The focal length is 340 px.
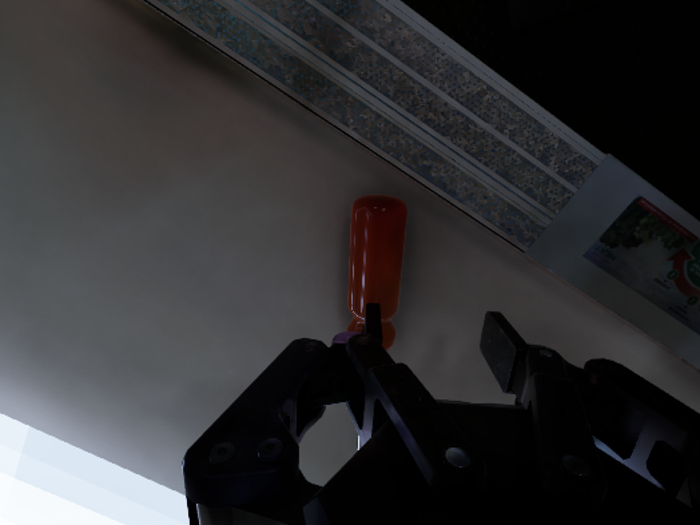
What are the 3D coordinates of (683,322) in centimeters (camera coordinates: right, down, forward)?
(37.6, 6.9, 35.2)

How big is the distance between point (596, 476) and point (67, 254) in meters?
0.279

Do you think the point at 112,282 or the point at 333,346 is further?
the point at 112,282

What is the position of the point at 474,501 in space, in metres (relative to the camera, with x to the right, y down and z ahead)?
(0.025, 0.047, 0.062)

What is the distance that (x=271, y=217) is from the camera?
198 millimetres

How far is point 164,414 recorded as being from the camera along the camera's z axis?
25.6 centimetres

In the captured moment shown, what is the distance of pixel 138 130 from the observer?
19.2 cm

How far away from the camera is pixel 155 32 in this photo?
0.176m

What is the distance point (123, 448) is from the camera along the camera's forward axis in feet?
0.893

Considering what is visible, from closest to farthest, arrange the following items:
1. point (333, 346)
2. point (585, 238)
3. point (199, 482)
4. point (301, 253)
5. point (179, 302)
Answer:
point (199, 482) < point (333, 346) < point (301, 253) < point (179, 302) < point (585, 238)

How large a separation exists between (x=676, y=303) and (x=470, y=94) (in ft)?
1.053

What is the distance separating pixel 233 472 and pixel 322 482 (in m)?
0.238

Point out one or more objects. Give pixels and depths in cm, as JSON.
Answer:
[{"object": "leaflet", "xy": [631, 250], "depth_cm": 33.5}]

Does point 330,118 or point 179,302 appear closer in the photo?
point 179,302

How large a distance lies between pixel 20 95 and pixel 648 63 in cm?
113.1

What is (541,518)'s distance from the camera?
0.060 m

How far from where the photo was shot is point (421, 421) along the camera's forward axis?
0.075 metres

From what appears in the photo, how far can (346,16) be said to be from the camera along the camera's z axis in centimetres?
30.7
